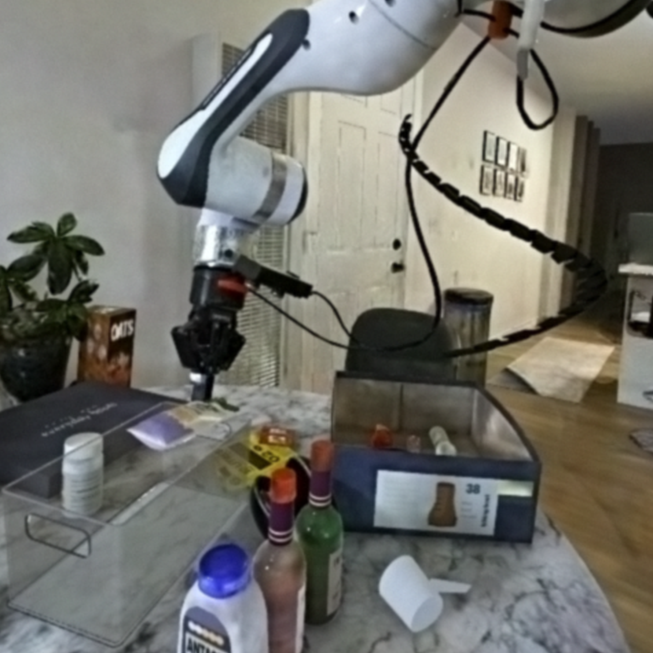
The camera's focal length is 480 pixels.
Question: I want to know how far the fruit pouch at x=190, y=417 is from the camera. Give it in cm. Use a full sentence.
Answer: Looking through the camera, the fruit pouch at x=190, y=417 is about 56 centimeters away.

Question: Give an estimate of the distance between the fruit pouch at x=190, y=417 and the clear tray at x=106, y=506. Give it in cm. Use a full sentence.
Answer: The actual distance between the fruit pouch at x=190, y=417 and the clear tray at x=106, y=506 is close to 20 centimeters.

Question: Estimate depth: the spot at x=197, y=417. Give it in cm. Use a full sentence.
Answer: From the lens, the spot at x=197, y=417 is about 56 centimeters away.

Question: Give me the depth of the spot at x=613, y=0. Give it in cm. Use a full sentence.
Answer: The spot at x=613, y=0 is at a depth of 32 centimeters.

